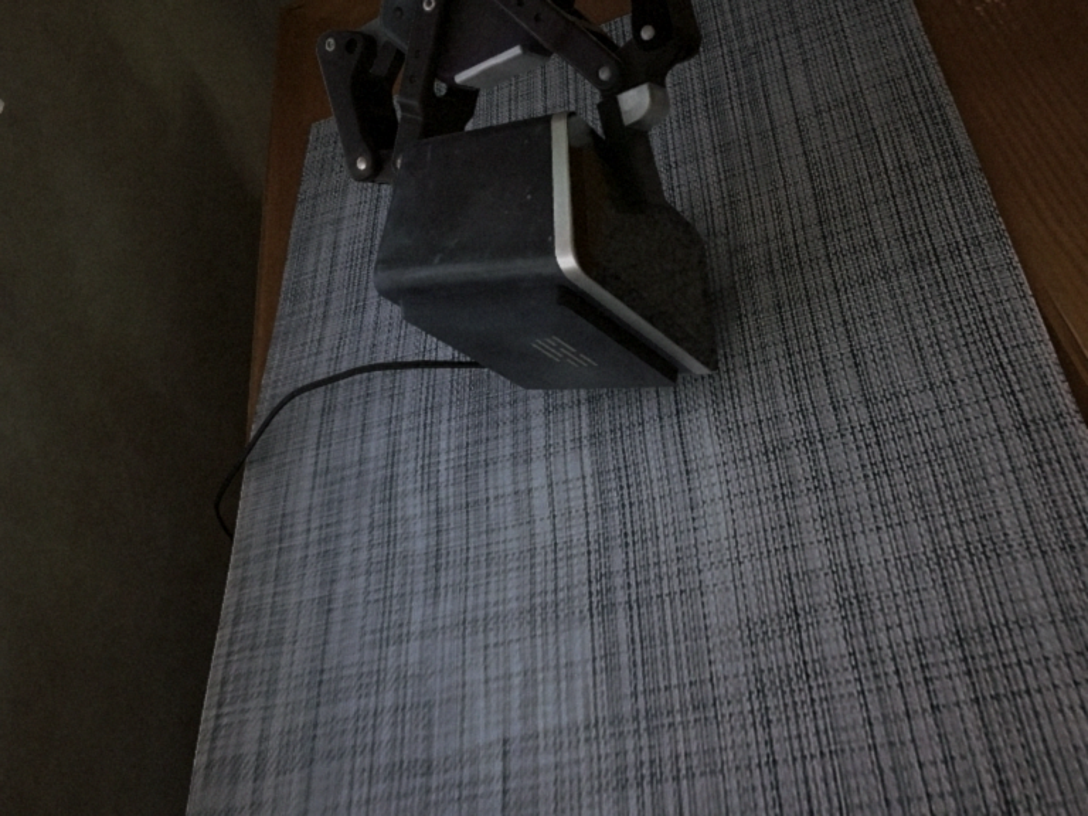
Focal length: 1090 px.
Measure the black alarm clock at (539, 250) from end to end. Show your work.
Actual size ≈ 12.3 cm
Edges: (376, 254), (705, 247)
Size in the image = √((705 - 376)² + (254 - 247)²) = 329 px
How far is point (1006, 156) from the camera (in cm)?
43.7
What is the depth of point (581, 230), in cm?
32.9
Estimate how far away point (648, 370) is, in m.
0.379
